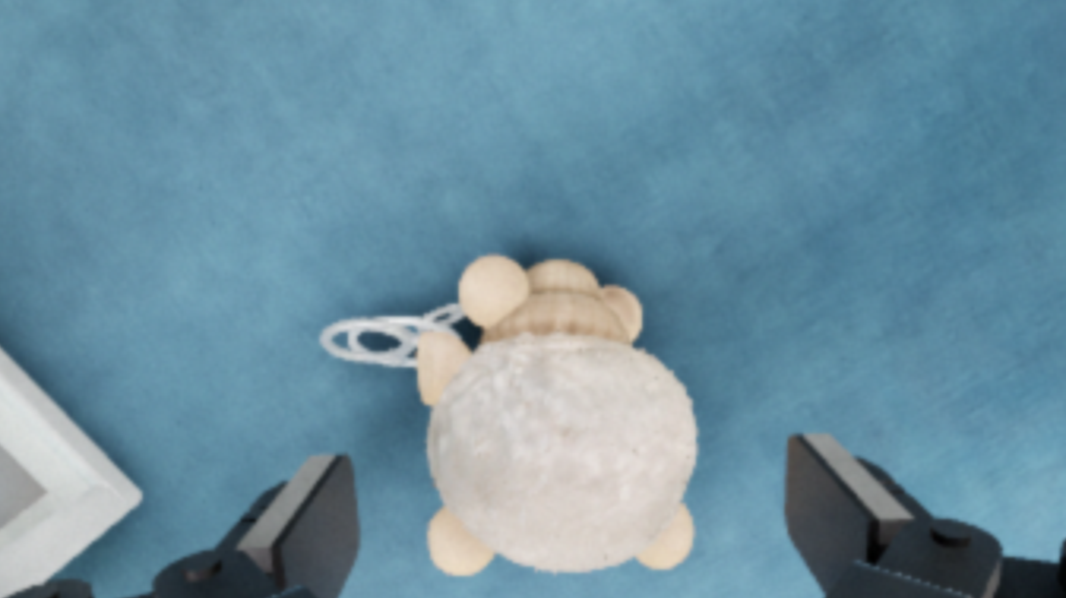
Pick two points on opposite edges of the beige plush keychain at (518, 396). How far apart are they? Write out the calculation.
Actual span ≈ 7.4 cm
Opposite edges: (459, 281), (606, 565)
Apparent span = √((606 - 459)² + (565 - 281)²) = 320 px
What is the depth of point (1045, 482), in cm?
21.8
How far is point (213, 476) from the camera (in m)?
0.213
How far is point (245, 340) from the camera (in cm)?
20.4
